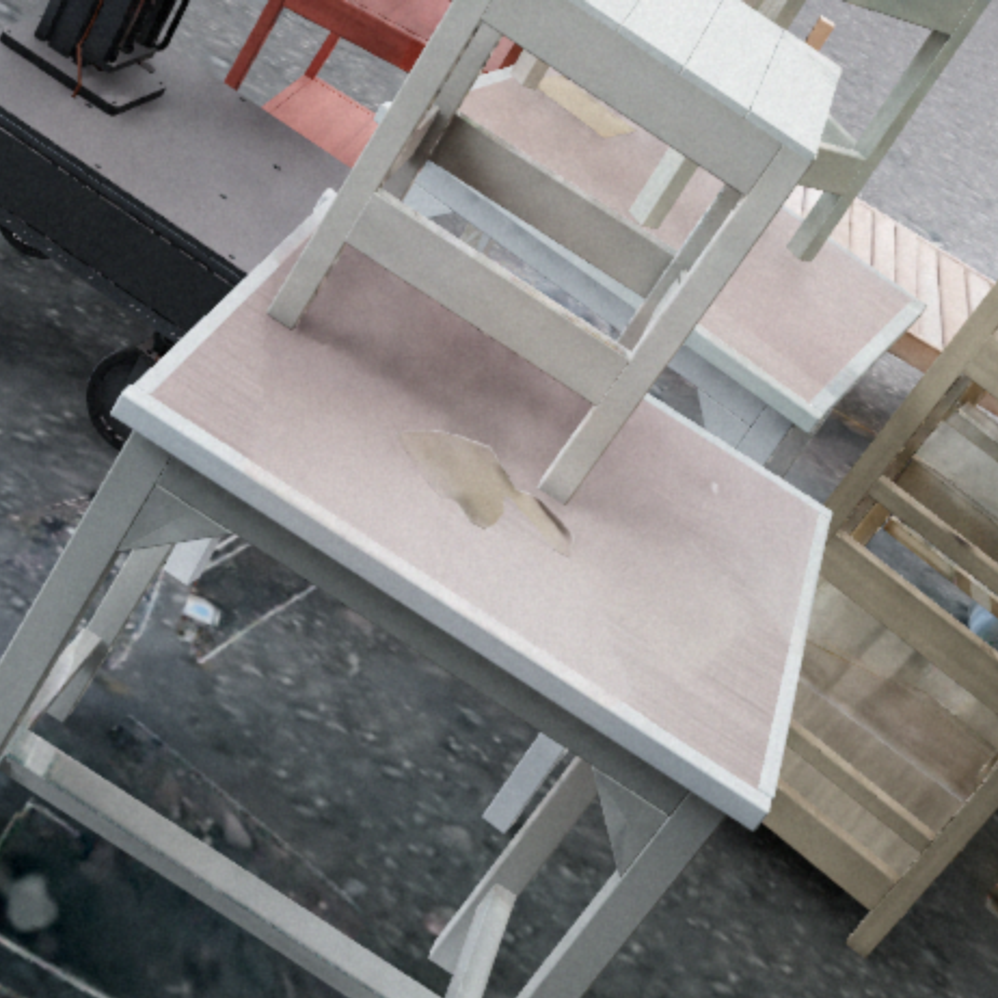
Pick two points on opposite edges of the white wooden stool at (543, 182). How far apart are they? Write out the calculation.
Real size ~ 31.0 cm
Opposite edges: (399, 90), (719, 295)
Size in the image = sqrt((719 - 399)**2 + (295 - 90)**2) = 380 px
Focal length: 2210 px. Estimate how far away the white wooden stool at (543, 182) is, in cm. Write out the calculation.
Distance from the camera = focal length * real size / size in the image = 2210 * 31.0 / 380 = 180.3 cm
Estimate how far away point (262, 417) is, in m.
1.758
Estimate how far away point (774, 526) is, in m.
2.113
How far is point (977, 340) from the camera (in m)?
2.647
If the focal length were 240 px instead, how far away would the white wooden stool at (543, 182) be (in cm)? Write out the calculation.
Distance from the camera = focal length * real size / size in the image = 240 * 31.0 / 380 = 19.6 cm
